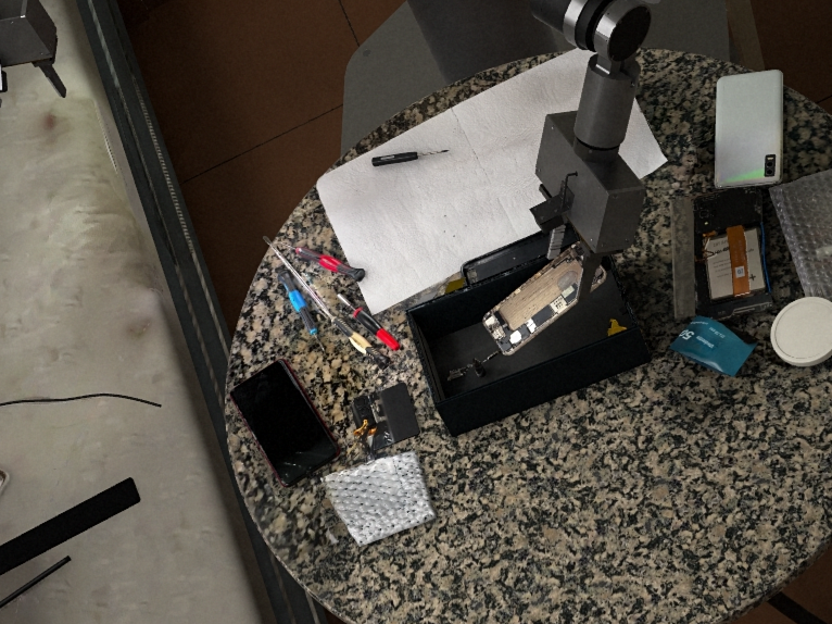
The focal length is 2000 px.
What's the depth of the blue packet in this frame?
A. 7 ft
B. 4 ft

A

Estimate how far the red-edged phone @ (300, 450) lies from the white phone @ (745, 103) in the physical scene.
A. 2 ft
B. 4 ft

A

